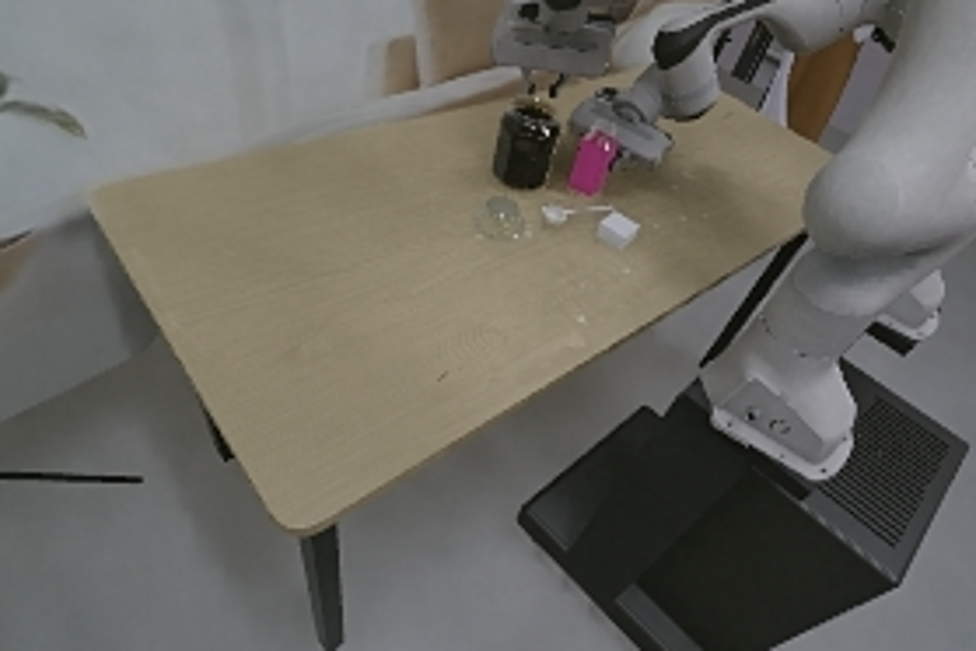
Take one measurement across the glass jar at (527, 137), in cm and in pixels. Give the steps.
Physical size ≈ 17.4 cm
Endpoints: (514, 192), (537, 98)
Size in pixels = √((537 − 514)² + (192 − 98)²) = 97 px
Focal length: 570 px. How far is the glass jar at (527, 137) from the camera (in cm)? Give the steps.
Depth = focal length × physical size / size in pixels = 570 × 17.4 / 97 = 102.2 cm
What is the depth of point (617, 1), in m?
0.812
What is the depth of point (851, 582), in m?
0.861
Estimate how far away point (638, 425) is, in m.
1.581
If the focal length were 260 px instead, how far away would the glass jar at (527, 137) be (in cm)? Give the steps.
Depth = focal length × physical size / size in pixels = 260 × 17.4 / 97 = 46.6 cm
